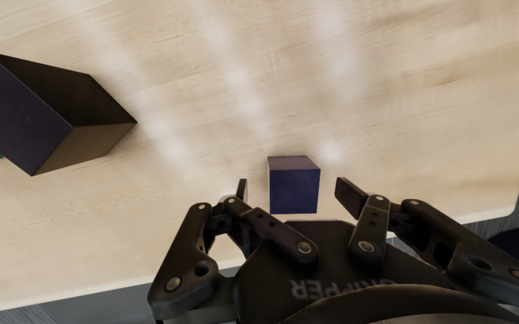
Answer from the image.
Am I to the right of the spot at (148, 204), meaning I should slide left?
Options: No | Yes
Yes
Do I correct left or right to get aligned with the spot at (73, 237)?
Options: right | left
left
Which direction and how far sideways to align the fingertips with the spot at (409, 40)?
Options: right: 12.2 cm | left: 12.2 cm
right: 12.2 cm
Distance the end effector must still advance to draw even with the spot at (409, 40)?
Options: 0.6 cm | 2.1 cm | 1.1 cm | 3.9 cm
3.9 cm
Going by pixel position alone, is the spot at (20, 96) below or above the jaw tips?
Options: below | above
above
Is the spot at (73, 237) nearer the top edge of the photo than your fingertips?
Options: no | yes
no
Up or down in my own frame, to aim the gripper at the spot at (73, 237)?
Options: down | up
down
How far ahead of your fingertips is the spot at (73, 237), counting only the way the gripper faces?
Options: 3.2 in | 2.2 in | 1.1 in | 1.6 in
1.6 in
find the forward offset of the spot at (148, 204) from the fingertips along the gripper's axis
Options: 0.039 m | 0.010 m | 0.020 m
0.039 m
